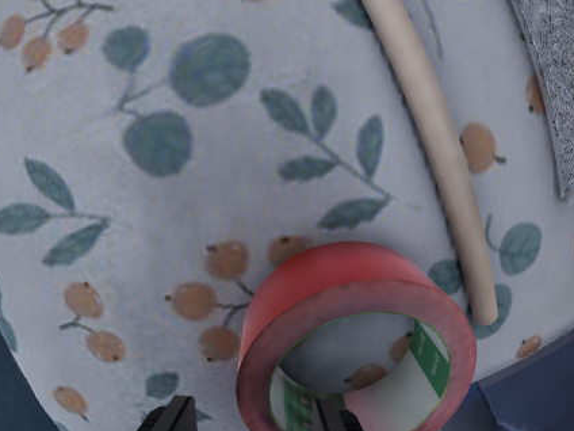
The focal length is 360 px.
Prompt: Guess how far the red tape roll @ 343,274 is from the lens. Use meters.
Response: 0.124 meters

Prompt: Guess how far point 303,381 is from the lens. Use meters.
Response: 0.177 meters

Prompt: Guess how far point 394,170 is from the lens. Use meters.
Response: 0.154 meters

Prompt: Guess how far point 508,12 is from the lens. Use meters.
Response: 0.138 meters

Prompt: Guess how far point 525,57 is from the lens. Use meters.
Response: 0.144 meters

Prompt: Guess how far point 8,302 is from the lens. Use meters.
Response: 0.161 meters

